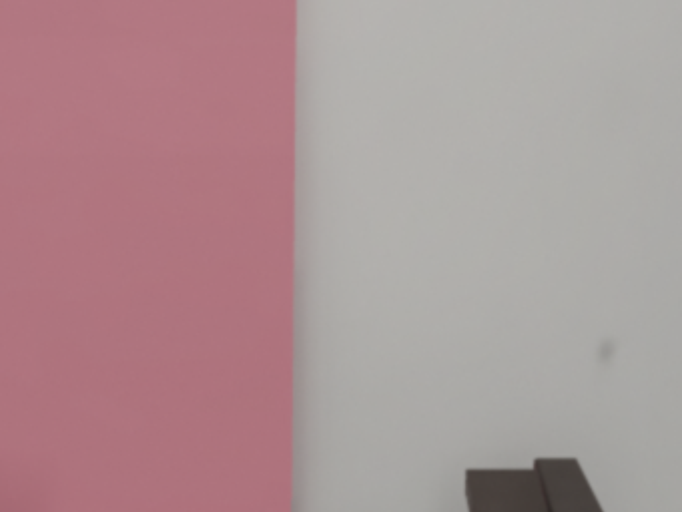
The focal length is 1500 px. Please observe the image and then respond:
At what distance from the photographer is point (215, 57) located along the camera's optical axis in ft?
0.728

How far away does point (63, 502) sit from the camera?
22.2 centimetres

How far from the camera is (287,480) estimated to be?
221 mm

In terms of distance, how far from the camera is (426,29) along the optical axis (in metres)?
0.223

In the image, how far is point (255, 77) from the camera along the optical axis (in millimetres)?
222

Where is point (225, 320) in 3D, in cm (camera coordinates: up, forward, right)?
(-0.9, 22.1, -1.7)

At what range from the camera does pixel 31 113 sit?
0.728 feet

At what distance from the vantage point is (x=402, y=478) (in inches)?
8.79

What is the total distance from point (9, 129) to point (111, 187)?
0.018m

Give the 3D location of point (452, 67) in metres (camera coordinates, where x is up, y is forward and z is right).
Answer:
(0.028, 0.223, 0.016)

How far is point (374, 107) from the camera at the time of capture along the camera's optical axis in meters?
0.223

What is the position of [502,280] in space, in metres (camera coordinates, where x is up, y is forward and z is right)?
(-0.003, 0.223, 0.024)

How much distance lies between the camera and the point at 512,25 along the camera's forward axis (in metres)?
0.223

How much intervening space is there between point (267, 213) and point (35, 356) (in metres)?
0.040
